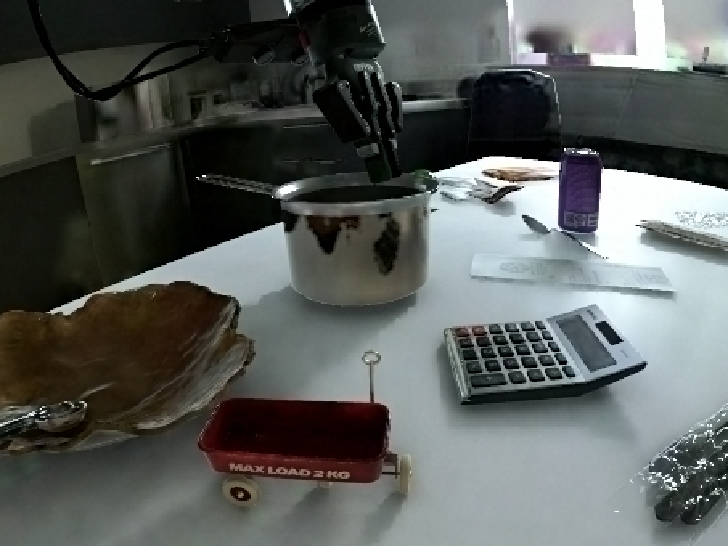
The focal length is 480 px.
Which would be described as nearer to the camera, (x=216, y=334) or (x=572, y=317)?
(x=216, y=334)

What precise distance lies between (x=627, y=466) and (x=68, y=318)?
0.456 m

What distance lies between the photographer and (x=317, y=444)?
10.11 inches

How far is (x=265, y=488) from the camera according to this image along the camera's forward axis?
0.253 meters

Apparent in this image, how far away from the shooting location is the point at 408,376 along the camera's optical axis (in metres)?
0.359

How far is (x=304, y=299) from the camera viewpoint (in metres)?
0.505

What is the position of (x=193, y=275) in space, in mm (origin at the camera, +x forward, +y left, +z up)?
(597, 219, -2)

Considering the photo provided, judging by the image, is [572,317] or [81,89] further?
[572,317]

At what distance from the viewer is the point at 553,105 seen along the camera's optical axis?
5.566 feet

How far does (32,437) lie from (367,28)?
17.25 inches

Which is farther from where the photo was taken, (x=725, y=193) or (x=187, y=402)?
(x=725, y=193)

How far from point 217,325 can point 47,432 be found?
0.158 meters

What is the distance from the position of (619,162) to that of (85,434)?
6.386 ft

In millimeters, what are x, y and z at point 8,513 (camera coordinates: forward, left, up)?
(215, 219, -147)

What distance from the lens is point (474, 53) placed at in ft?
6.991

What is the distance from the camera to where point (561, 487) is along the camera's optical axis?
0.240 m

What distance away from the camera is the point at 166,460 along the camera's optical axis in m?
0.275
